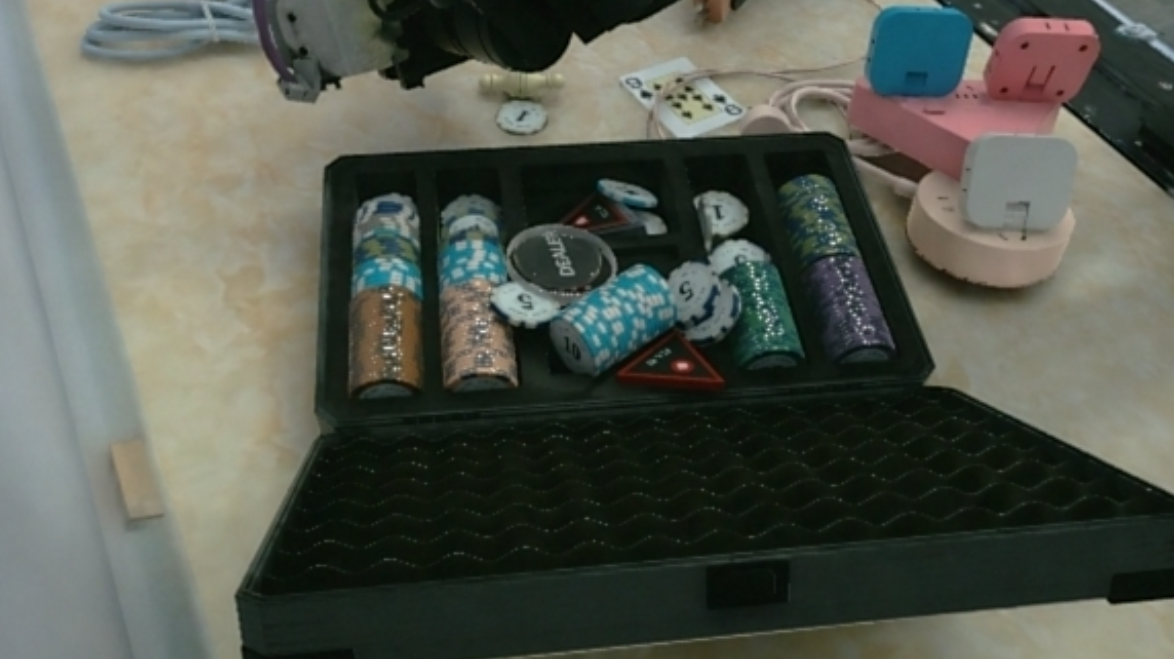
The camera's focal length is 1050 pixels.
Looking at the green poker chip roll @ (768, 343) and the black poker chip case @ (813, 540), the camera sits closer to the black poker chip case.
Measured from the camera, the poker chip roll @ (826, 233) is 61.3 centimeters away.
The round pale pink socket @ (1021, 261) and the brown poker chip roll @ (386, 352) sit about 39.8 centimeters from each other.
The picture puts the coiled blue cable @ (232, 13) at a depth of 80.5 centimeters.
